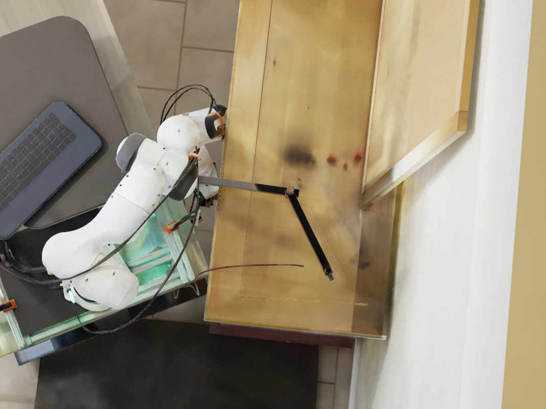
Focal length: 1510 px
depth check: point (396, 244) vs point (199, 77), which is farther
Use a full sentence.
Measured from the camera, the farther of point (396, 244) and point (199, 77) is point (199, 77).
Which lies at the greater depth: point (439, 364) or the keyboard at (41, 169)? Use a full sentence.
Of point (439, 364) and the keyboard at (41, 169), the one farther from the camera is the keyboard at (41, 169).
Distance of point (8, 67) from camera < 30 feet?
Yes.
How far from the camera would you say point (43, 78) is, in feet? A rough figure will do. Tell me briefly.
Along the camera's viewing axis, point (43, 78) is 13 feet out.
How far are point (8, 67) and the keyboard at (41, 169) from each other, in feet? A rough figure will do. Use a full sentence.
The vector from point (8, 67) to the keyboard at (41, 169) has a length of 1 foot.
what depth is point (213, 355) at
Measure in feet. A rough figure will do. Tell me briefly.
Looking through the camera, point (213, 355) is about 16 feet away.
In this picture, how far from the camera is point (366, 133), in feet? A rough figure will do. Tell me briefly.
Point (366, 133) appears at a camera distance of 13 feet.
